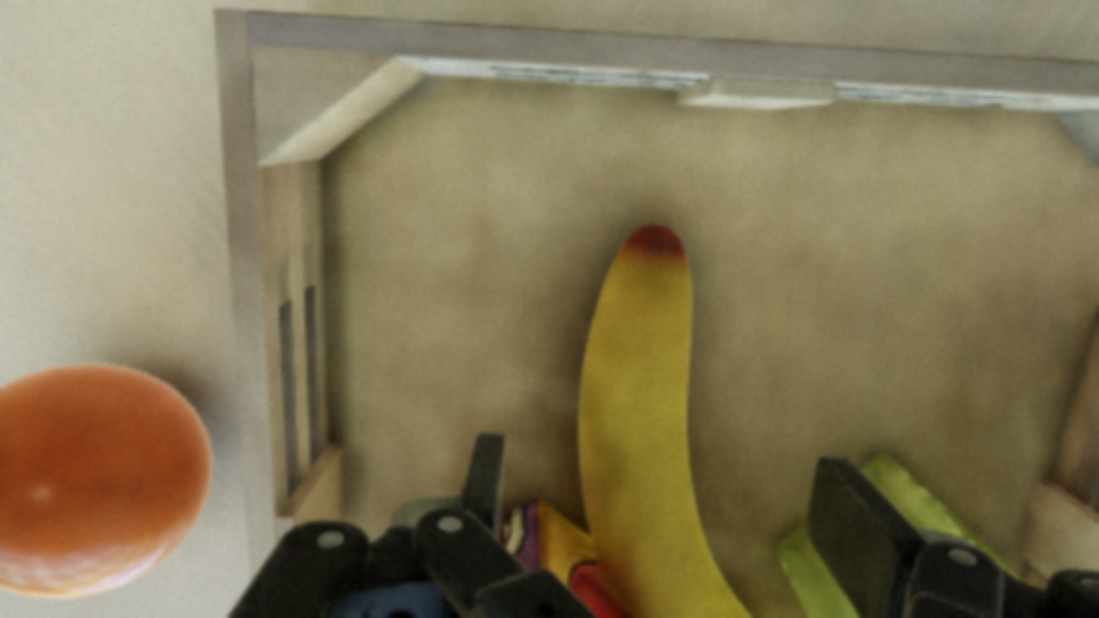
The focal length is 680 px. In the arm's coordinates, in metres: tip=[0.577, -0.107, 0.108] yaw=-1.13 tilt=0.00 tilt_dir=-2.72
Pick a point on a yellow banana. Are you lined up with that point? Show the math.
Yellow banana: pixel (625, 363)
Going straight down, the gripper lands at: (637, 411)
Offset right in the picture ≈ -0.004 m
Offset up in the picture ≈ 0.014 m
Picture right, in the arm's axes = (cos(yaw), sin(yaw)) = (cos(-1.13), sin(-1.13)) = (0.427, -0.904)
Picture up, in the arm's axes = (-sin(yaw), cos(yaw)) = (0.904, 0.427)
Move = offset right · picture right + offset up · picture up = -0.004 · (0.427, -0.904) + 0.014 · (0.904, 0.427) = (0.011, 0.010) m
New position = tip + move = (0.577, -0.107) + (0.011, 0.010) = (0.588, -0.097) m
Distance to move = √(0.011² + 0.010²) = 0.015 m
Lined up (within 0.02 m)? 0.015 < 0.02, so yes
